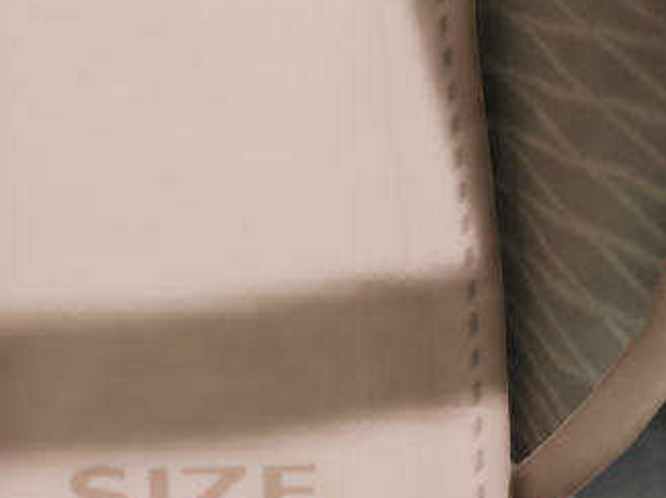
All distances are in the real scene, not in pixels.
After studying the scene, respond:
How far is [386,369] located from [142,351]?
0.02m

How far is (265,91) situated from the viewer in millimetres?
117

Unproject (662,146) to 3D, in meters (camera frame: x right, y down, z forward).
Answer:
(0.026, -0.008, 0.101)

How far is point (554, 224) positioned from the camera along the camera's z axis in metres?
0.12

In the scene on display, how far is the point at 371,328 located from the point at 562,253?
0.02m

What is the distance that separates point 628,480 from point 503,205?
0.03 meters

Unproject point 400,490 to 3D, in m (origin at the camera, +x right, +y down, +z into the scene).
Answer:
(0.007, 0.024, 0.121)

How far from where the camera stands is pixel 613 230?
0.353ft

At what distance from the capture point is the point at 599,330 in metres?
0.11

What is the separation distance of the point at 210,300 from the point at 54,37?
29mm

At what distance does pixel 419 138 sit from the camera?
0.397ft

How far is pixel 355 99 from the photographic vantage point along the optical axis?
11.9 cm

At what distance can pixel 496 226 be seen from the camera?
12.4cm

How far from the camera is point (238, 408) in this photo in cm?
11.8

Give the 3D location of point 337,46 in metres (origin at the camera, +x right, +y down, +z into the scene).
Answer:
(0.000, -0.019, 0.118)

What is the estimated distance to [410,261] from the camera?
0.12m
